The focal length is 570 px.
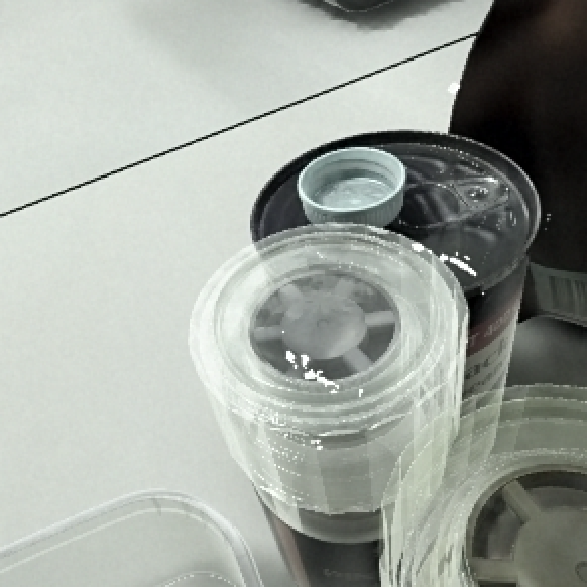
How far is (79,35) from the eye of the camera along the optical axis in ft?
2.03

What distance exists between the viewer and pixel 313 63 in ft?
1.54

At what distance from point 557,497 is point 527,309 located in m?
0.19

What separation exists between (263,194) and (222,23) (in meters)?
0.48

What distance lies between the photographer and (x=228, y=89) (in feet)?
1.51

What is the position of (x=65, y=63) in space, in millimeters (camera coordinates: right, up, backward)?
(-242, 243, -563)

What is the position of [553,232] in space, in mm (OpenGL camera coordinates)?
(88, 22, -208)

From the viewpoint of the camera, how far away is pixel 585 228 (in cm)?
20.5

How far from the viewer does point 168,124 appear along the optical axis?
43.4cm

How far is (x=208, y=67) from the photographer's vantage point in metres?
0.50

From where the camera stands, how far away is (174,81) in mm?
488

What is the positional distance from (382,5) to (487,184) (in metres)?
0.44

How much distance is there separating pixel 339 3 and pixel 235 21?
4.75 inches

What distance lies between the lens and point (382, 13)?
0.52 metres

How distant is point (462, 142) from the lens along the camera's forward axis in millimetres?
174

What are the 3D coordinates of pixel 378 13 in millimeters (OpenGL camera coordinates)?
(74, 260, -521)
